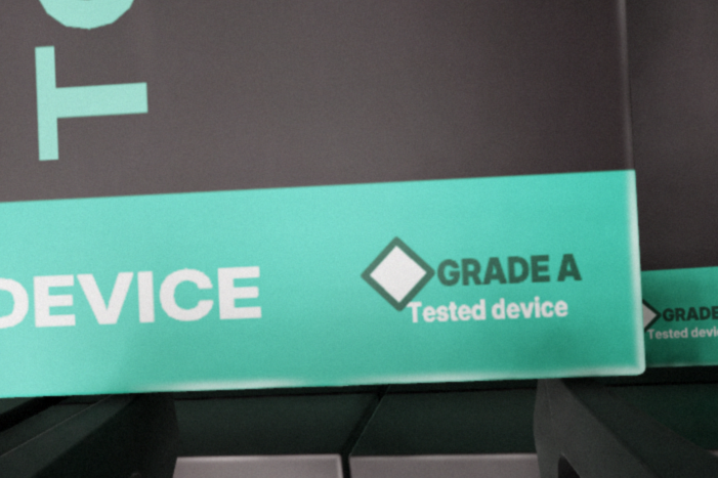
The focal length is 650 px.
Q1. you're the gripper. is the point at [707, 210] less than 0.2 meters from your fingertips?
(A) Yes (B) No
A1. A

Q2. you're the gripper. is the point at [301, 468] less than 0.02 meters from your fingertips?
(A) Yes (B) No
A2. B

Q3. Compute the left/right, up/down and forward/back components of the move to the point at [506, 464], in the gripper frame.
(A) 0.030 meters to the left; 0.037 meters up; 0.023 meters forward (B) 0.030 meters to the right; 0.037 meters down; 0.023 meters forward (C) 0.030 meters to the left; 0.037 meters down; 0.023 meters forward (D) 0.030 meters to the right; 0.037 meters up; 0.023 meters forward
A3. B

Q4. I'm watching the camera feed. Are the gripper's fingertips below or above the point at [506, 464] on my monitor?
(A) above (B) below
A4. A

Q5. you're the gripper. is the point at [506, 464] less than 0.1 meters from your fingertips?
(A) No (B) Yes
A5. B

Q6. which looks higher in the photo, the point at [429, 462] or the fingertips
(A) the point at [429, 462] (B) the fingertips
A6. B

